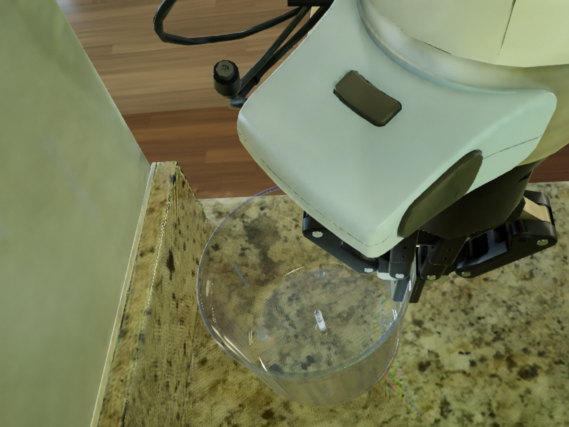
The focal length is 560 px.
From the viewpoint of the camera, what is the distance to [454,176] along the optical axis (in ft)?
0.535

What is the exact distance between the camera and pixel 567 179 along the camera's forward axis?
1.560 meters

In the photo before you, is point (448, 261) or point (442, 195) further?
point (448, 261)

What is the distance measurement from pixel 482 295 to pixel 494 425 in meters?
0.106

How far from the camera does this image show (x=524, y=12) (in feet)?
0.449

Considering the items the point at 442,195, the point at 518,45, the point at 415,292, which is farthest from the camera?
the point at 415,292

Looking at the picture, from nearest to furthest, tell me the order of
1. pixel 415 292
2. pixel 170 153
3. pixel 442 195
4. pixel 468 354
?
pixel 442 195, pixel 415 292, pixel 468 354, pixel 170 153

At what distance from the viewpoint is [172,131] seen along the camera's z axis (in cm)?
192.5

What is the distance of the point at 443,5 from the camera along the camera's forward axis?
14.4cm

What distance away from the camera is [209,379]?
47.8cm

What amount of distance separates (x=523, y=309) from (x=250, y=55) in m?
1.762

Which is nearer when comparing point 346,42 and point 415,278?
point 346,42

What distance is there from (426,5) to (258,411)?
15.02 inches

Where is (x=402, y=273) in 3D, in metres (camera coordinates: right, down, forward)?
(0.067, 0.034, 0.317)

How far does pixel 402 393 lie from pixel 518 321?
0.113 m

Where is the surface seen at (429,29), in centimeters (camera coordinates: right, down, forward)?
(3.9, -4.9, 15.0)

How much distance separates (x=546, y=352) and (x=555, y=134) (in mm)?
323

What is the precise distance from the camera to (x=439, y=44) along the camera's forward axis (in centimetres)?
15.1

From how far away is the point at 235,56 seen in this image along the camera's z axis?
2.078 metres

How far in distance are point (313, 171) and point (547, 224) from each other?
16.7 centimetres

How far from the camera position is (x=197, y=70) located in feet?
6.798

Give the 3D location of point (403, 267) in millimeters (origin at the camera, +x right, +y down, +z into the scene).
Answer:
(66, 30, 311)
